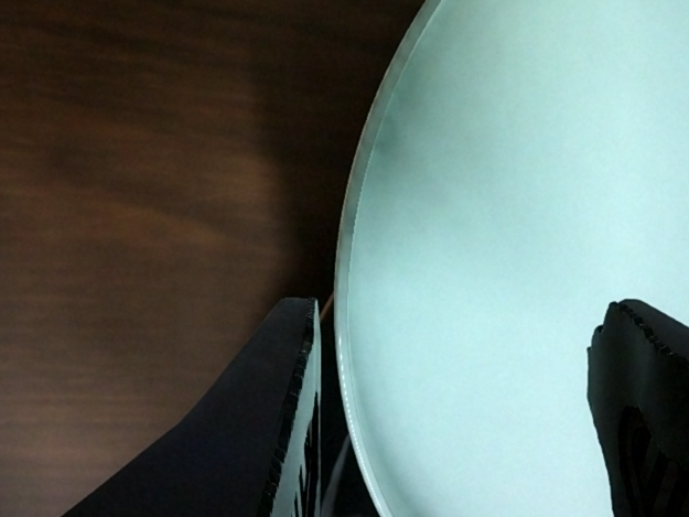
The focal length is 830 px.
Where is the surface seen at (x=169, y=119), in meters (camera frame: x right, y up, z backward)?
(-0.038, 0.030, -0.181)

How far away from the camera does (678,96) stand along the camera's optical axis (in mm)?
185

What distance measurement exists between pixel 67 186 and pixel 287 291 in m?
0.052

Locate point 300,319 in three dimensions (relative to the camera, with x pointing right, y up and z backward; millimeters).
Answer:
(-5, -6, -88)

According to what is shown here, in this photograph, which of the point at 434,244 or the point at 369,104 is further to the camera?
the point at 369,104

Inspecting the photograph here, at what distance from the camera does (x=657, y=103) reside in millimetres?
183

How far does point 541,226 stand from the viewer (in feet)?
0.583

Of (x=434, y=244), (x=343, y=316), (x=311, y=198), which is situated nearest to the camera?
(x=343, y=316)

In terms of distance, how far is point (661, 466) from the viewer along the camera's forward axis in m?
0.084

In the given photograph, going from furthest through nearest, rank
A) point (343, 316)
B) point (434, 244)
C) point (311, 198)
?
point (311, 198), point (434, 244), point (343, 316)

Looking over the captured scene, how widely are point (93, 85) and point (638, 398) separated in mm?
134

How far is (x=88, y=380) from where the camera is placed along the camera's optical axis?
17.8cm

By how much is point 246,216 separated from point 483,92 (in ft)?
0.192

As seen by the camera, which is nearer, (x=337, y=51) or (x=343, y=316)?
(x=343, y=316)

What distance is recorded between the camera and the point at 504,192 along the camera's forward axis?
0.568 ft

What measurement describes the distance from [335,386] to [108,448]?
2.07 inches

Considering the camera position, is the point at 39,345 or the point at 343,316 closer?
the point at 343,316

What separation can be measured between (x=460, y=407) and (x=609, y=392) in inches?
3.39

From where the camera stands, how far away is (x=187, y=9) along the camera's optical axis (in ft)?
0.597

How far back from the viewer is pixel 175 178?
18.2cm

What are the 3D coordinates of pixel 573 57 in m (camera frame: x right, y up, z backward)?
(0.048, 0.042, -0.174)

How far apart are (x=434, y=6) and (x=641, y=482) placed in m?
0.086

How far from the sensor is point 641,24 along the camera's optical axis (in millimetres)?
178
